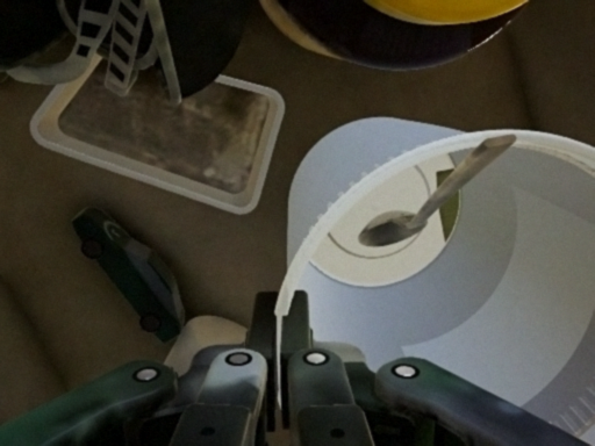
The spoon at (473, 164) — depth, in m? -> 0.147 m
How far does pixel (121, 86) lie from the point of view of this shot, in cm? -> 24.2 cm
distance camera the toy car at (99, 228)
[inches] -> 10.4 in
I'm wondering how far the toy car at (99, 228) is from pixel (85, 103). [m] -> 0.056 m
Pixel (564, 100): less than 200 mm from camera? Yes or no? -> No
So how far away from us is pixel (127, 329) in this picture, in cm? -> 30.5 cm
